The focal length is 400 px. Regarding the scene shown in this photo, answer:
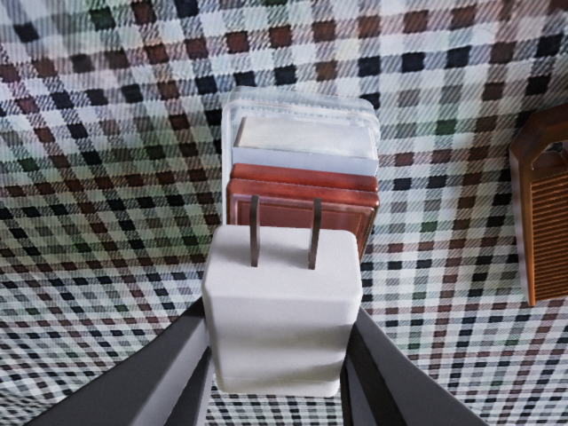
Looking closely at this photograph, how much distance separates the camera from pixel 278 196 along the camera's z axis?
10.8 cm

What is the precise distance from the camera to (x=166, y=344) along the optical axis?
7.8 cm

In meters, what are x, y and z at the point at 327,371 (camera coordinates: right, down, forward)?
(0.012, 0.042, 0.106)

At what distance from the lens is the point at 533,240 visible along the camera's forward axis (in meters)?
0.17

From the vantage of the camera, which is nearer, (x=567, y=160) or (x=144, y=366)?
(x=144, y=366)

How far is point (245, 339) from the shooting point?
0.10 metres

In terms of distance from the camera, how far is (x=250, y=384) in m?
0.11

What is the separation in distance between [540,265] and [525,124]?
2.84 inches

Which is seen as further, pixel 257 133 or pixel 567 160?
pixel 567 160

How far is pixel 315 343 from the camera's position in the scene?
9.7 centimetres

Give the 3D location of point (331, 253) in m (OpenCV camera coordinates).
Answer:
(0.011, 0.009, 0.095)

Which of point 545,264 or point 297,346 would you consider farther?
point 545,264

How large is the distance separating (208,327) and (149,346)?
0.068 feet

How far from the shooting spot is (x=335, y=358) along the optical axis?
10.2 cm

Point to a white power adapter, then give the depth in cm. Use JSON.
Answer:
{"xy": [266, 331], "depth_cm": 9.4}

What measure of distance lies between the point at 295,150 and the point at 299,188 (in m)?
0.01

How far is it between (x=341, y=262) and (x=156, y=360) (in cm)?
4.4

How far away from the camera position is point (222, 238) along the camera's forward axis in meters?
0.10
